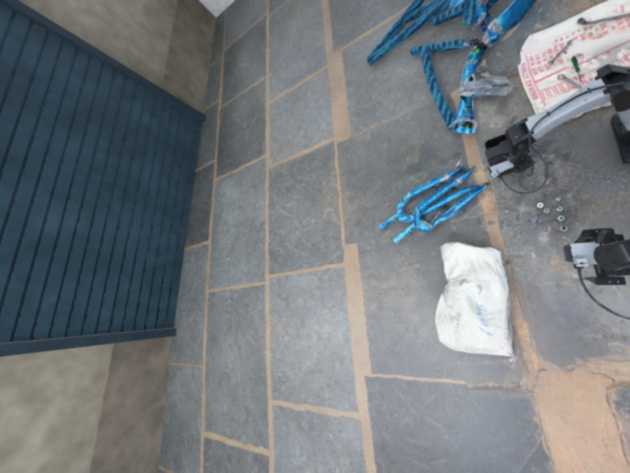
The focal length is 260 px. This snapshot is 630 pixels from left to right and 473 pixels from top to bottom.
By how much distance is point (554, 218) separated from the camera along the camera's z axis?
0.914 metres

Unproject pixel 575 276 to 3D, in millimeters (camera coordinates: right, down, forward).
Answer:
(974, 150, 846)

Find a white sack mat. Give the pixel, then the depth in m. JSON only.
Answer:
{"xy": [595, 48], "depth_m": 0.940}

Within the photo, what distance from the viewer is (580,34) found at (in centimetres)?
98.1

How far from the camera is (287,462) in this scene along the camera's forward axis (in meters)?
1.487

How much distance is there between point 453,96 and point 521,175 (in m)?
0.563

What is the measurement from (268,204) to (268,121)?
77.2cm

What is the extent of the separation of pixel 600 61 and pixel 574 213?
64.9cm

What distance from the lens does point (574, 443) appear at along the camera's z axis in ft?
2.541

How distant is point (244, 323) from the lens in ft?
6.202

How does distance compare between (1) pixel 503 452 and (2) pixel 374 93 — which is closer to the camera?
(1) pixel 503 452

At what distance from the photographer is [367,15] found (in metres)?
1.779

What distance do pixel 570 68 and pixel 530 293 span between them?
3.222 feet

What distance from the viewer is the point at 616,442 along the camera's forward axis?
0.719m

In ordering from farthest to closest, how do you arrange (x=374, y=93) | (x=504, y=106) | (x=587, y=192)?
(x=374, y=93) > (x=504, y=106) > (x=587, y=192)

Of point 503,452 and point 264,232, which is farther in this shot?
point 264,232

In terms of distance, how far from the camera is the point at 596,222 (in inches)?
32.94

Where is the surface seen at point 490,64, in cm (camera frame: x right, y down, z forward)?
(88.2, -85.7, 118.3)

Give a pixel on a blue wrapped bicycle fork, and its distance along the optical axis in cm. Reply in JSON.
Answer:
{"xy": [416, 220], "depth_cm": 119.4}

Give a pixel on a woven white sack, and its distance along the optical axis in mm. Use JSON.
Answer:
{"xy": [470, 302], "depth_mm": 936}
